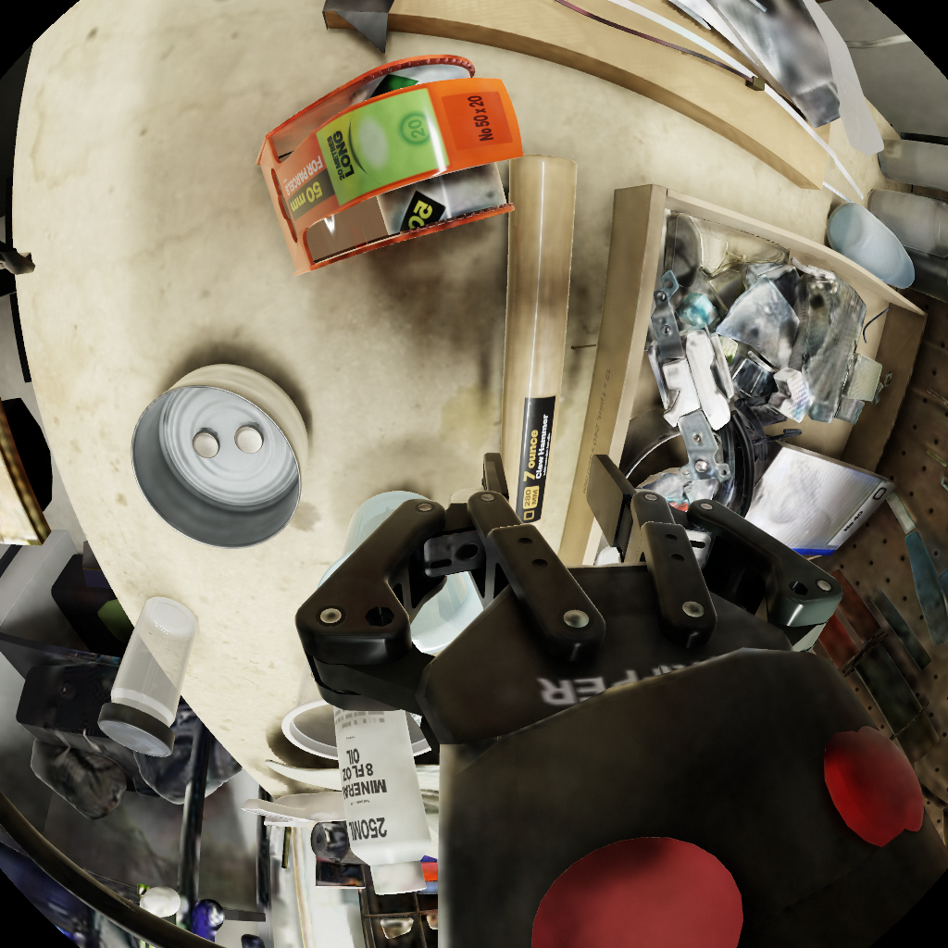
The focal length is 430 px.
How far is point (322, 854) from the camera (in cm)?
49.7
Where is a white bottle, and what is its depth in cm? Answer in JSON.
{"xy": [400, 830], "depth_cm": 18.6}
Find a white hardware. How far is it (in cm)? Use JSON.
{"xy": [689, 353], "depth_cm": 16.9}
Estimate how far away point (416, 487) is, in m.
0.228
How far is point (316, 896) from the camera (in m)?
0.703
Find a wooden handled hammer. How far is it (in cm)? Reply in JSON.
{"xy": [534, 392], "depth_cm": 18.9}
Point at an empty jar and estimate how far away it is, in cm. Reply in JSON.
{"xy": [157, 653], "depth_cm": 19.9}
